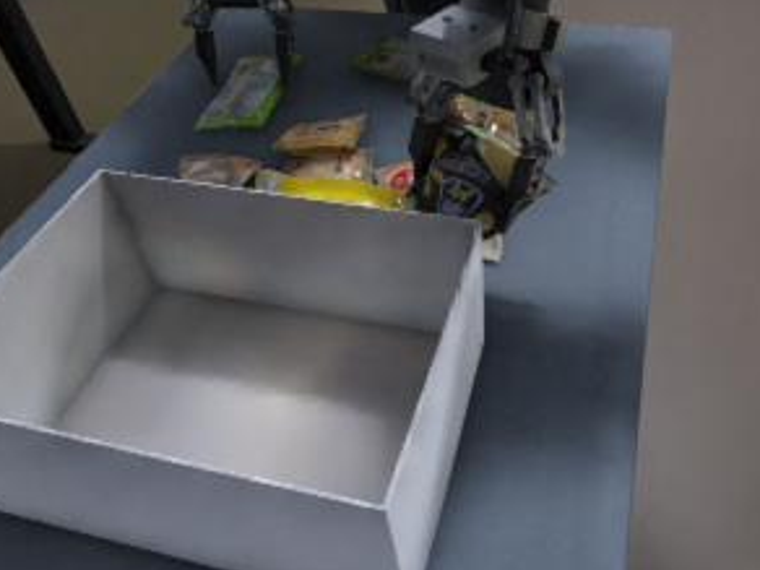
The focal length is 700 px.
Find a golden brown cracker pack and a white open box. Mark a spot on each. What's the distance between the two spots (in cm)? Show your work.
Golden brown cracker pack: pixel (324, 141), depth ≈ 68.2 cm
White open box: pixel (282, 446), depth ≈ 48.3 cm
Difference across the image ≈ 25.7 cm
Depth difference = 68.2 − 48.3 = 19.9 cm
Distance = √(difference across the image² + depth difference²) = √(25.7² + 19.9²) = 32.5 cm
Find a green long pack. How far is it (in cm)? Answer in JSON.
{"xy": [251, 89], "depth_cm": 78.4}
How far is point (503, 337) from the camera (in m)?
0.541
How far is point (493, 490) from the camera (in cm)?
45.5
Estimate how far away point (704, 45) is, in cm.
194.3
